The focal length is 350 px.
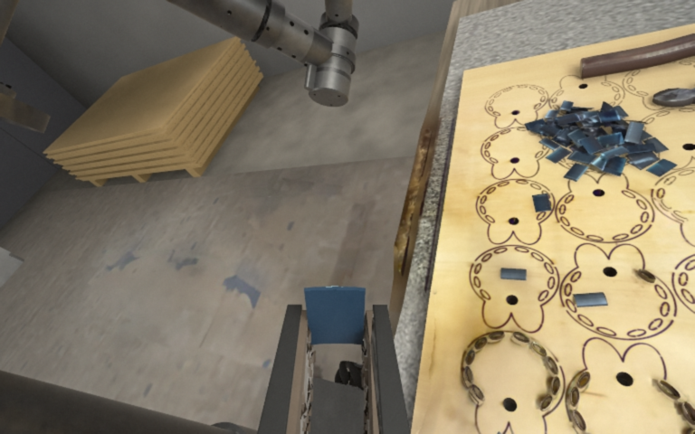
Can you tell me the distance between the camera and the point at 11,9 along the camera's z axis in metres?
0.270

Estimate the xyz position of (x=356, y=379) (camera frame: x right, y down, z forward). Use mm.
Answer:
(29, 547, 1173)

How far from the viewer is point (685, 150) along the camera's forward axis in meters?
0.368

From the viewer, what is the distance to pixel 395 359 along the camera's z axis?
0.284 ft

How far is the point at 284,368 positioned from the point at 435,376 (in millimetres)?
289

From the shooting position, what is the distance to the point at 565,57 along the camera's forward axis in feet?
1.735

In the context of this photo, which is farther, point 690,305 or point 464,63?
point 464,63

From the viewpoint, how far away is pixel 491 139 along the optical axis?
486 mm

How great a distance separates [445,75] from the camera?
0.719m

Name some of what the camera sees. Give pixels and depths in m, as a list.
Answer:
- flat blue rectangular tile (337,310): 0.093 m

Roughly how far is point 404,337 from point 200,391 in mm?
1593

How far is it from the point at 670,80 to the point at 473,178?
262 mm

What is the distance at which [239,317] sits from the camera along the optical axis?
1794 millimetres

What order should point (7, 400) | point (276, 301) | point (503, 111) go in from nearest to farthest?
point (7, 400) → point (503, 111) → point (276, 301)

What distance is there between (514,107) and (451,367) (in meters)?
0.379

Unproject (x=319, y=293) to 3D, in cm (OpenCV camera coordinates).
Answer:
(-0.7, 2.0, 8.9)

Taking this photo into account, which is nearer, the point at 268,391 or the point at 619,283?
the point at 268,391

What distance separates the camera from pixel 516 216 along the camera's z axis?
40.0 cm
